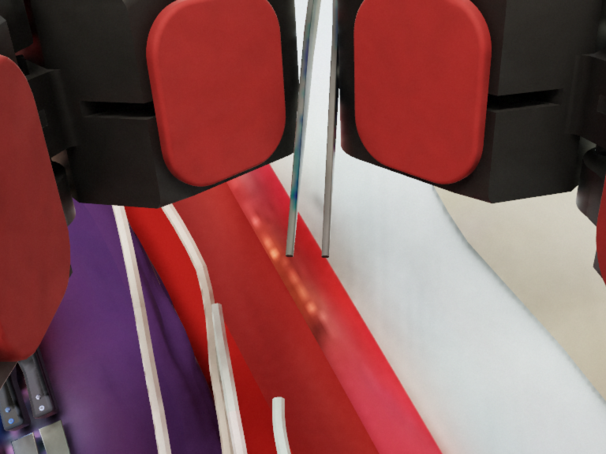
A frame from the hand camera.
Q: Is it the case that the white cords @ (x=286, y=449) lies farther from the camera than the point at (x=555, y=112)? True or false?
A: true
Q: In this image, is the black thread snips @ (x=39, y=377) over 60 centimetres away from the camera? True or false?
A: false
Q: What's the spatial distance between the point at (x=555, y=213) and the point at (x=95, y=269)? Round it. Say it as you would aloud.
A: twenty-one centimetres
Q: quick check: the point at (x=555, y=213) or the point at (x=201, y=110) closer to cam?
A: the point at (x=201, y=110)
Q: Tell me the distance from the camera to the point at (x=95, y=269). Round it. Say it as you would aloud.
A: thirty-one centimetres
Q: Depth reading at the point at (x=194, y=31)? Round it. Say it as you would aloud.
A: eleven centimetres
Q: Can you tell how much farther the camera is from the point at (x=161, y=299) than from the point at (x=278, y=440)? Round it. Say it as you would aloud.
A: eleven centimetres
